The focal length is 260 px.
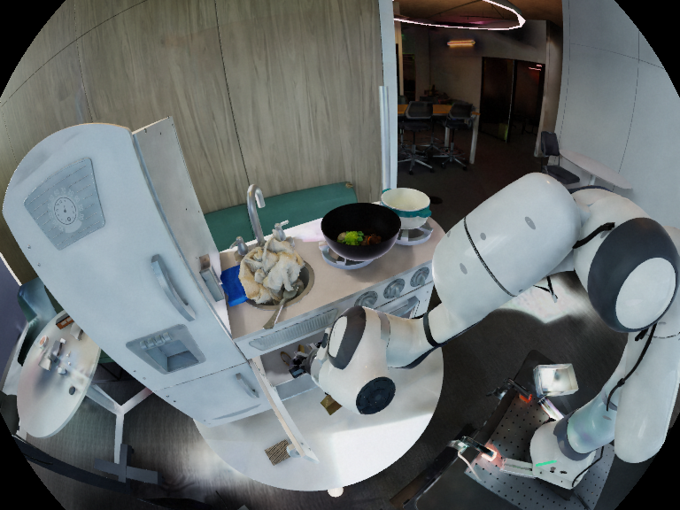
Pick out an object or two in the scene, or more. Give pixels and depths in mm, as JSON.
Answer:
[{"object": "striped square block", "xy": [282, 454], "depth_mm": 598}, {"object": "sink basin", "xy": [307, 278], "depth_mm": 583}, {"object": "black bowl", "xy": [350, 220], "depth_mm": 620}]

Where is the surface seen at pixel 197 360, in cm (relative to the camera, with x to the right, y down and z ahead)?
(-28.5, 21.2, 43.4)

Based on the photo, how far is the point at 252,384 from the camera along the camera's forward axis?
0.553 metres

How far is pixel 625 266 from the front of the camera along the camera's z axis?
0.350 feet

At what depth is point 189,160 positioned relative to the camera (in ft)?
4.711

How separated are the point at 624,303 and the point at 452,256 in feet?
0.587

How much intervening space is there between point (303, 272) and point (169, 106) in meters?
1.493

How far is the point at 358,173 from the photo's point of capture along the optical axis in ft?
6.082

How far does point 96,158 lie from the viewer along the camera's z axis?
0.611ft

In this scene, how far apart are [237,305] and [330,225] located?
0.894ft

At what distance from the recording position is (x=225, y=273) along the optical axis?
56.2 cm

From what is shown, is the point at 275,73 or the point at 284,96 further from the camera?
the point at 284,96

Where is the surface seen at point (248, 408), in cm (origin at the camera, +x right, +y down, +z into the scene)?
(-26.2, 43.9, 61.6)

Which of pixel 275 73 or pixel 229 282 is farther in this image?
pixel 275 73

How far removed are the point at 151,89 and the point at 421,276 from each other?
1799 millimetres

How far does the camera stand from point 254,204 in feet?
1.829

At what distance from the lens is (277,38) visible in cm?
113.2

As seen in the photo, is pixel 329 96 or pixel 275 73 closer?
pixel 275 73
